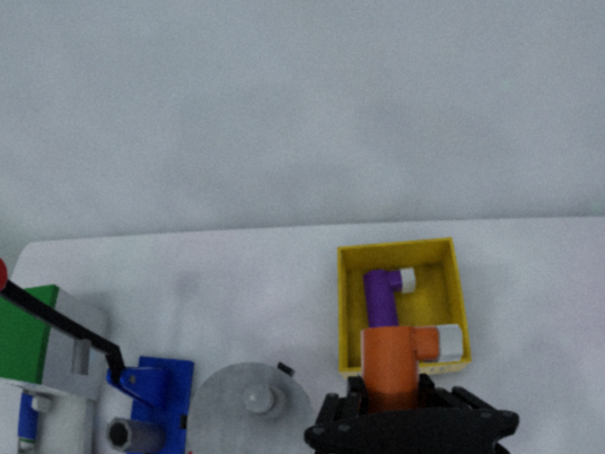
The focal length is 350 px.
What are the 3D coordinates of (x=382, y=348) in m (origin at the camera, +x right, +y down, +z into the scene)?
(0.041, 0.062, 0.170)

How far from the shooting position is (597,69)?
0.673 ft

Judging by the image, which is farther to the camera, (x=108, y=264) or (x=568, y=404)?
(x=108, y=264)

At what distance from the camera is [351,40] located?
0.778ft

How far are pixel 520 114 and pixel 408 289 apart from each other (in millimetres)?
211

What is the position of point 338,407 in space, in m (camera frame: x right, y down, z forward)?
(0.017, 0.084, 0.149)

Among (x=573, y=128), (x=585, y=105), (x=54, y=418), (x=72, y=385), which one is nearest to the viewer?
(x=585, y=105)

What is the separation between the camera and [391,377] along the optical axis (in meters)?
0.163

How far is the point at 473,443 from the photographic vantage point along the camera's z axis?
0.322 ft

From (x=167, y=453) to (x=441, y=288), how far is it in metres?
0.358

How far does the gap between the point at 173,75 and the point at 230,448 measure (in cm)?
30.8

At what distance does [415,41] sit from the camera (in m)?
0.230

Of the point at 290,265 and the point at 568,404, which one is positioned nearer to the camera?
the point at 568,404

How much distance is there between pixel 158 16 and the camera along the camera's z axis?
0.732 feet

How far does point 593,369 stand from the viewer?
0.875 feet

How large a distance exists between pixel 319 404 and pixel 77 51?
0.415 meters

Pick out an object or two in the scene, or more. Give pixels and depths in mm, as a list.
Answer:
- canister (274, 406): 208 mm

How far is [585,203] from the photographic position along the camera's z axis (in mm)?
353
